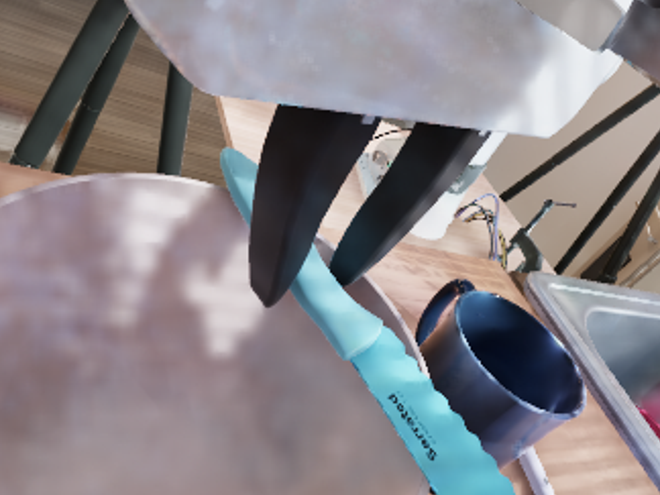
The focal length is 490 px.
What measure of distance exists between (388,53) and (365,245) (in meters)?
0.116

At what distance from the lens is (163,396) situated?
0.791ft

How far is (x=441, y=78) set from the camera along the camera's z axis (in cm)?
13.3

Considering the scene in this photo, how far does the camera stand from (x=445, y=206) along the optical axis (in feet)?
2.527

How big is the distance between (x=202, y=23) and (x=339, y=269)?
160 mm

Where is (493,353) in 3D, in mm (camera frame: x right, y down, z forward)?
(109, 71, 311)

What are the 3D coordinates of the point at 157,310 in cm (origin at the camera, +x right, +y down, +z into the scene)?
(-9.1, 3.5, 26.4)

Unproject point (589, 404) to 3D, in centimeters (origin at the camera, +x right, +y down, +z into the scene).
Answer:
(24.0, 14.5, 42.4)

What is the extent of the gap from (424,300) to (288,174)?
307mm

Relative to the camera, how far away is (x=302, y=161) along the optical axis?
14.3 centimetres

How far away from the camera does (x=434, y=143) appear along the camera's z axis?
196 millimetres

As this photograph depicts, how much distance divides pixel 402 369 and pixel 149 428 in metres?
0.121

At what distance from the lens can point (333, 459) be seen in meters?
0.231

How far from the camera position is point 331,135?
0.443ft

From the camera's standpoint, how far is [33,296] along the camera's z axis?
21.7 centimetres

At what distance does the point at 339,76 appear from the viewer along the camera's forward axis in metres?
0.109
